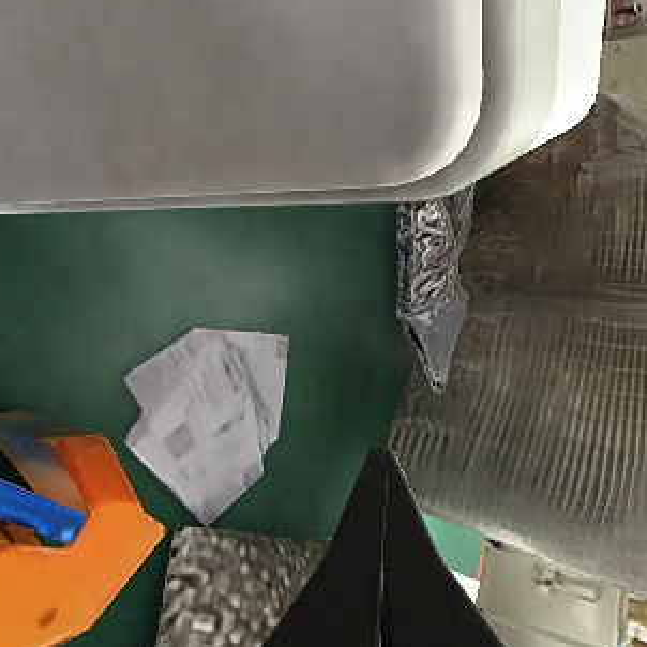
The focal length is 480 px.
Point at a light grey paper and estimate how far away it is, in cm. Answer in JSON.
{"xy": [202, 450], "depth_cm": 27.7}
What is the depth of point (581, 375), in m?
0.52
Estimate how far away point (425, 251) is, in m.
0.48
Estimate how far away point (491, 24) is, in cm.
6.2
